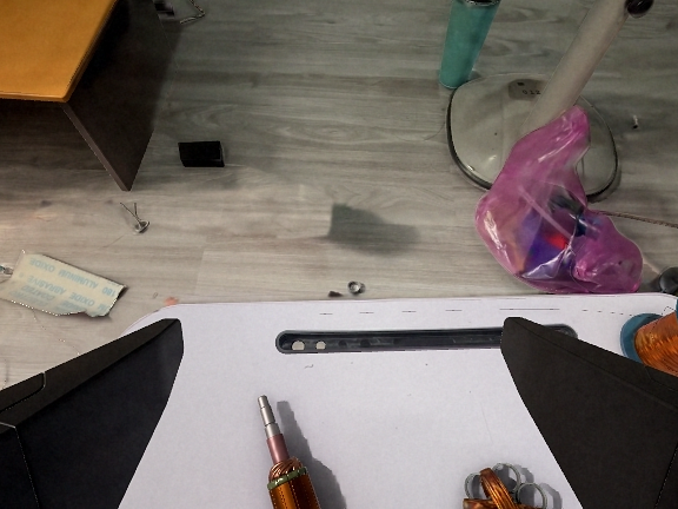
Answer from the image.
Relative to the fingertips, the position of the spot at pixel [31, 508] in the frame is lower.
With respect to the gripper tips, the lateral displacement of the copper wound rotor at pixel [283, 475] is 3.9 cm to the left.
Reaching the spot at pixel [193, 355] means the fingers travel 12.6 cm to the left, 14.9 cm down and 23.0 cm forward.
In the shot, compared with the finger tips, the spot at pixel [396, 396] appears lower.
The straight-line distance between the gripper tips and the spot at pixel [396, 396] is 27.2 cm.
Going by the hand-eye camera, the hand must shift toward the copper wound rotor down.
